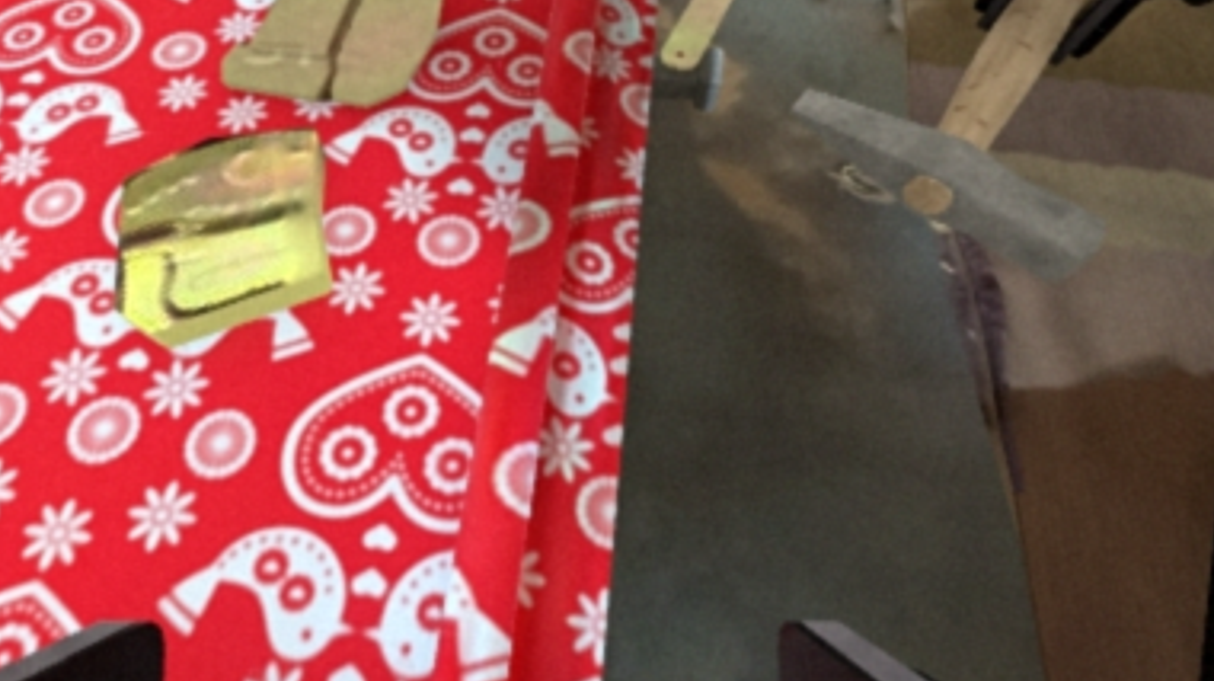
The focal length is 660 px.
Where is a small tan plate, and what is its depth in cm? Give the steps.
Position in the image: (321, 20)
Edges: (265, 18), (434, 38)
Size in pixels = √((434 - 265)² + (38 - 18)²) = 170 px
Physical size ≈ 6.3 cm
Depth = focal length × physical size / size in pixels = 660 × 6.3 / 170 = 24.5 cm
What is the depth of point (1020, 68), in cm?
27.0
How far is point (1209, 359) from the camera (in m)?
0.320
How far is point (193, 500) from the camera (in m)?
0.176
